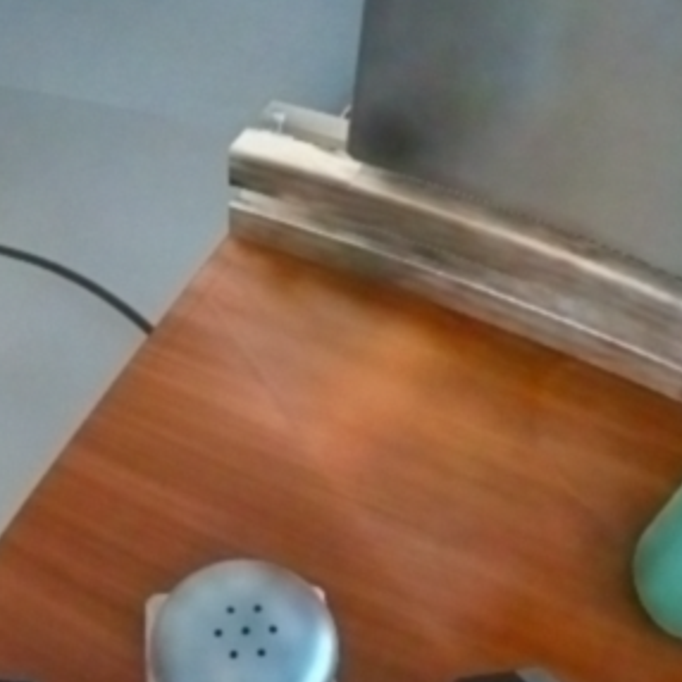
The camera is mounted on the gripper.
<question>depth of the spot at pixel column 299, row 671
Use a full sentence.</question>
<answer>The distance between the lens and the spot at pixel column 299, row 671 is 76 millimetres.</answer>
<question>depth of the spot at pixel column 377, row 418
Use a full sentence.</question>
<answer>The distance between the lens and the spot at pixel column 377, row 418 is 200 millimetres.</answer>
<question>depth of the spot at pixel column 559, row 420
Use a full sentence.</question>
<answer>The distance between the lens and the spot at pixel column 559, row 420 is 209 millimetres.</answer>
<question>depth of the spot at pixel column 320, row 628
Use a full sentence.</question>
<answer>The distance between the lens and the spot at pixel column 320, row 628 is 82 millimetres.</answer>
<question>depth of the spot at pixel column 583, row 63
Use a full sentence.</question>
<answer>The distance between the lens and the spot at pixel column 583, row 63 is 167 millimetres.</answer>
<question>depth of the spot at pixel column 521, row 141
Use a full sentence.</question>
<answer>The distance between the lens and the spot at pixel column 521, row 141 is 190 millimetres.</answer>
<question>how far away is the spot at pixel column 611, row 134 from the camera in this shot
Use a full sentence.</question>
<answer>The z-distance from the camera to the spot at pixel column 611, row 134 is 178 millimetres.</answer>
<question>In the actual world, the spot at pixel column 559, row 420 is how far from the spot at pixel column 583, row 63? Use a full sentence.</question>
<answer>The Euclidean distance from the spot at pixel column 559, row 420 to the spot at pixel column 583, row 63 measures 108 millimetres.</answer>
